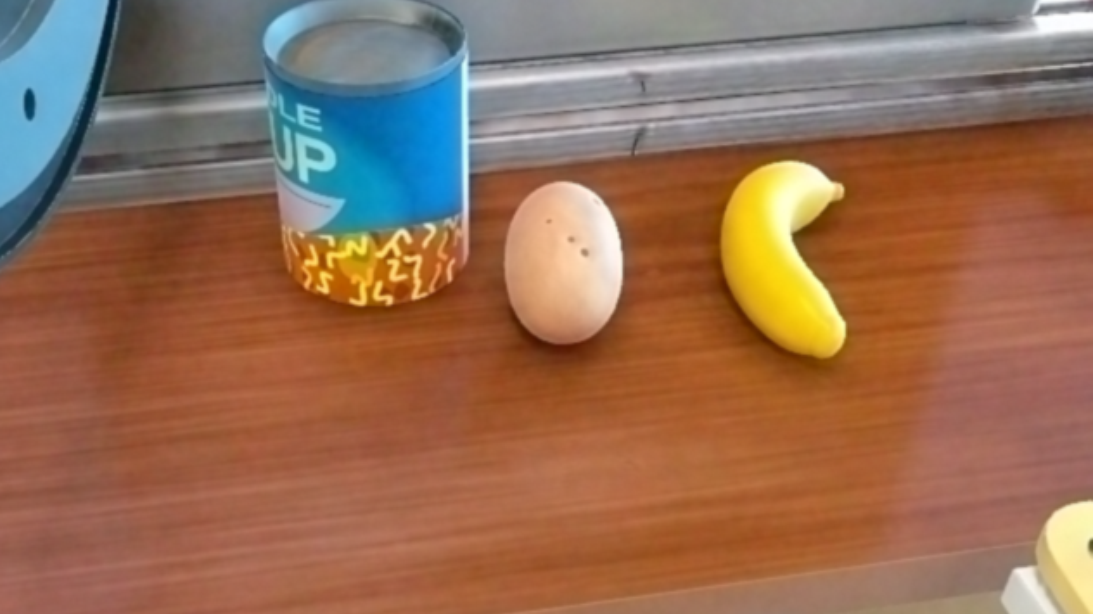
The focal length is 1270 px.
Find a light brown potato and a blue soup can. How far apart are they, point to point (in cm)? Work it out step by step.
Light brown potato: at (561, 239), depth ≈ 38.0 cm
Blue soup can: at (400, 90), depth ≈ 36.9 cm
Difference in the image plane ≈ 6.4 cm
Depth difference = 38.0 - 36.9 = 1.1 cm
Straight-line distance = √(difference in the image plane² + depth difference²) = √(6.4² + 1.1²) = 6.5 cm
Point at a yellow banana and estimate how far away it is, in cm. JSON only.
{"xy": [803, 191], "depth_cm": 42.7}
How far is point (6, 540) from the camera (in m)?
0.339
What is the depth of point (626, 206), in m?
0.461
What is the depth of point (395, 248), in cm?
40.1
